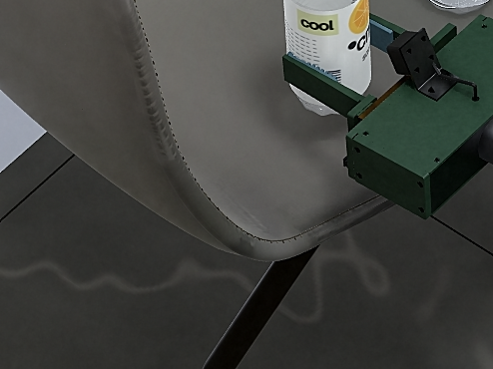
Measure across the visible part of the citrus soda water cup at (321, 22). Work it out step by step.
Actual span ≈ 6.0 cm
Edge pixels: (285, 24), (369, 21)
Apparent span = √((369 - 285)² + (24 - 21)²) = 84 px
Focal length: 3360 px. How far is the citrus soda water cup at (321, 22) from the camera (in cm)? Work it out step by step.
Depth = focal length · actual span / apparent span = 3360 · 6.0 / 84 = 240.0 cm
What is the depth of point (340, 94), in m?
2.374
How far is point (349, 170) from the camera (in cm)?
235.0
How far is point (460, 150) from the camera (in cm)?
232.2
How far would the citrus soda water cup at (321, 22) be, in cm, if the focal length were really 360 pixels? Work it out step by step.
Depth = focal length · actual span / apparent span = 360 · 6.0 / 84 = 25.7 cm
